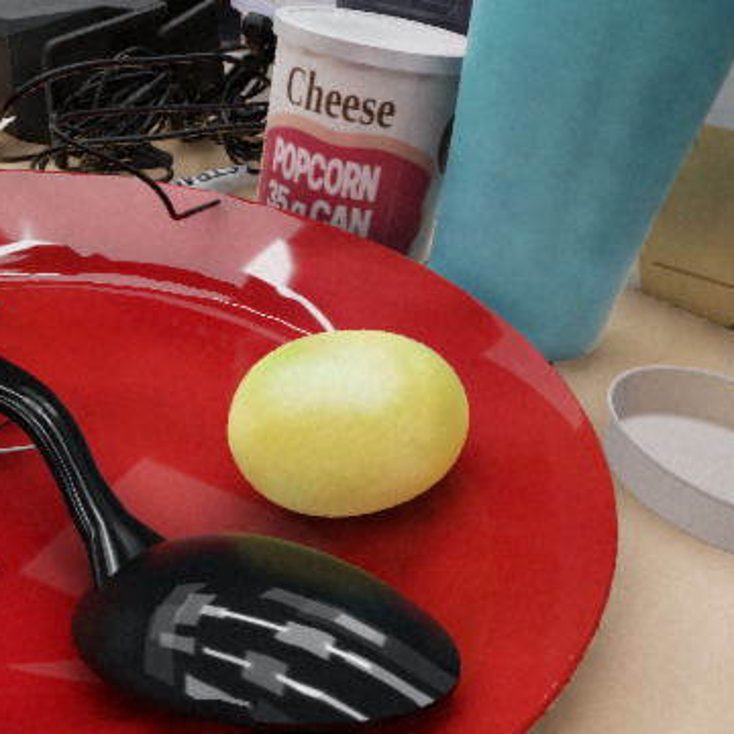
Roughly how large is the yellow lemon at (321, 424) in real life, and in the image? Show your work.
True size ≈ 5.6 cm
Endpoints: (228, 424), (468, 424)
Size in pixels = 468 - 228 = 240 px
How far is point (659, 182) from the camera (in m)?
0.26
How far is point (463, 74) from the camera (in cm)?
27.5
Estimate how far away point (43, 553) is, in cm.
17.8
